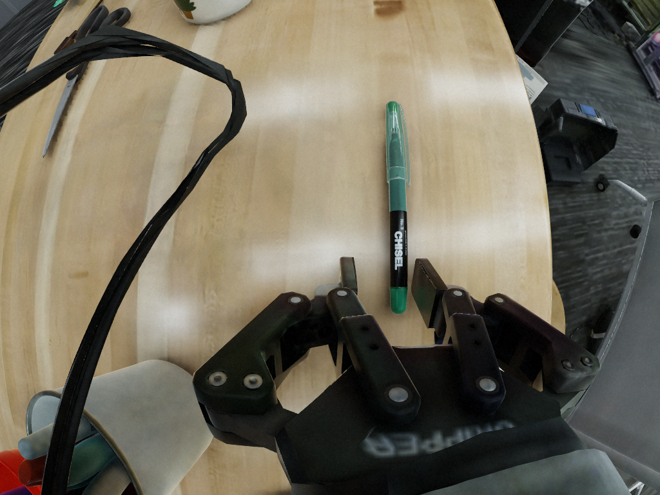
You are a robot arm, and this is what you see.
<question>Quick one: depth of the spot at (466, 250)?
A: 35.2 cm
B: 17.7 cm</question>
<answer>B</answer>
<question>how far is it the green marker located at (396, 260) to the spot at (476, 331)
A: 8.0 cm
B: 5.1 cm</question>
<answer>A</answer>
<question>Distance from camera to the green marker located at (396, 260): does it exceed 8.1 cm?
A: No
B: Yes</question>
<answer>B</answer>
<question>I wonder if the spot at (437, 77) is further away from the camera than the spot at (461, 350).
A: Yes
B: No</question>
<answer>A</answer>
